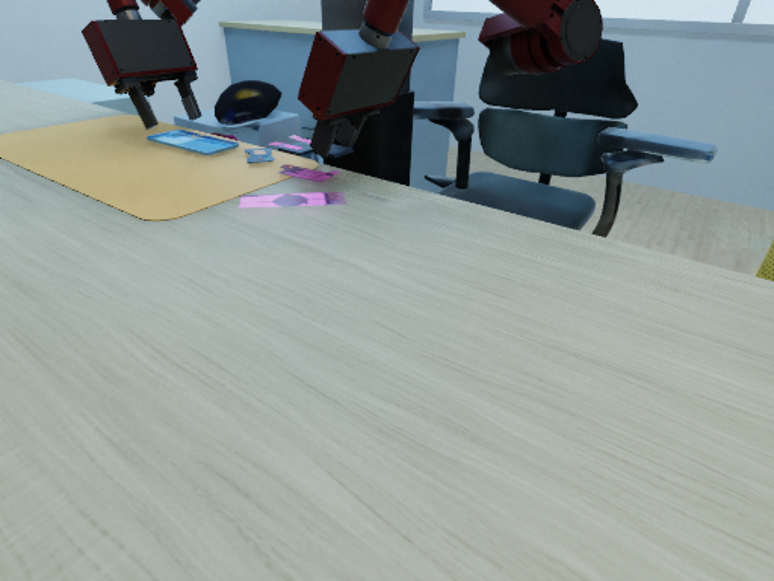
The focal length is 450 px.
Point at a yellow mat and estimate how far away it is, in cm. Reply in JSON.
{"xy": [162, 185], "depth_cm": 62.7}
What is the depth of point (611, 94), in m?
1.24
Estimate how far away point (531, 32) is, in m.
0.61
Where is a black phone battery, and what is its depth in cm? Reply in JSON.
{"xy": [295, 150], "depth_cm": 63.7}
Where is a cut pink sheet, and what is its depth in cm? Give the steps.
Pixel: (304, 173)
Endpoints: (282, 170), (331, 177)
Size in the image = sqrt((331 - 282)^2 + (177 - 170)^2) = 49 px
Actual size ≈ 7.6 cm
Distance from the camera = focal length * actual size / size in the image = 450 * 7.6 / 49 = 69.8 cm
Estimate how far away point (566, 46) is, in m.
0.59
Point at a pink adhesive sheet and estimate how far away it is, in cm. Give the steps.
Pixel: (294, 200)
Endpoints: (240, 201), (344, 198)
Size in the image = sqrt((344 - 240)^2 + (201 - 198)^2) = 104 px
Actual size ≈ 13.4 cm
Distance from the camera = focal length * actual size / size in the image = 450 * 13.4 / 104 = 58.0 cm
